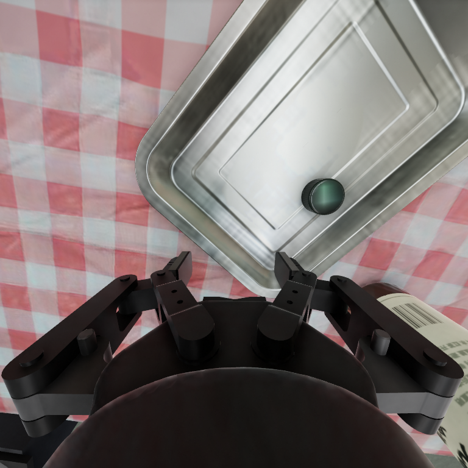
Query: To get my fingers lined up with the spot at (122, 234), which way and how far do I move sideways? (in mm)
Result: Should be 109 mm left.
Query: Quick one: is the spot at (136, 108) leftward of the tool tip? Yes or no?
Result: Yes
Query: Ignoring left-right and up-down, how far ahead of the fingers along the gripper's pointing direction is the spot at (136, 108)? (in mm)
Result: 23 mm from the fingertips.
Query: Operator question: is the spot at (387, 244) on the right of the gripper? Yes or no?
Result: Yes
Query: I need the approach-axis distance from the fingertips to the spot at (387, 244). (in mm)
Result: 22 mm more.
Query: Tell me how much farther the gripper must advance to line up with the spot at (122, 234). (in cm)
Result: That'd be 2.6 cm.
